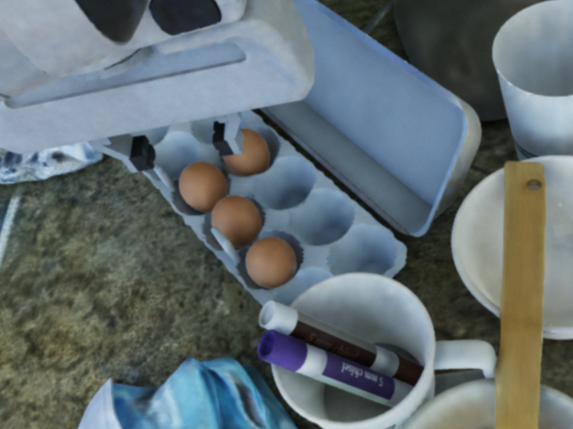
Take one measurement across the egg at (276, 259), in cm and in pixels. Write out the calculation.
Real span ≈ 3.6 cm
Opposite edges: (247, 269), (295, 254)
Apparent span = √((295 − 247)² + (269 − 254)²) = 50 px
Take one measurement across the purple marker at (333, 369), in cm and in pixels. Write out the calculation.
Real span ≈ 1.8 cm
Opposite edges: (328, 384), (339, 356)
Apparent span = √((339 − 328)² + (384 − 356)²) = 30 px
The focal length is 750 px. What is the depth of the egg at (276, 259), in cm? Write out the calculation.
Distance = focal length × real span / apparent span = 750 × 3.6 / 50 = 54.0 cm
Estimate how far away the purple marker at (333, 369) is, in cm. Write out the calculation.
Distance = focal length × real span / apparent span = 750 × 1.8 / 30 = 45.0 cm
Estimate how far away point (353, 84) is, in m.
0.580
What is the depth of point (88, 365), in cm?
57.1
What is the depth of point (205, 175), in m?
0.575
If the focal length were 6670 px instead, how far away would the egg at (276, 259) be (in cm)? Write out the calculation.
Distance = focal length × real span / apparent span = 6670 × 3.6 / 50 = 480.2 cm
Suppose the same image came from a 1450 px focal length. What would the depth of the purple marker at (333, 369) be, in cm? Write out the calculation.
Distance = focal length × real span / apparent span = 1450 × 1.8 / 30 = 87.0 cm
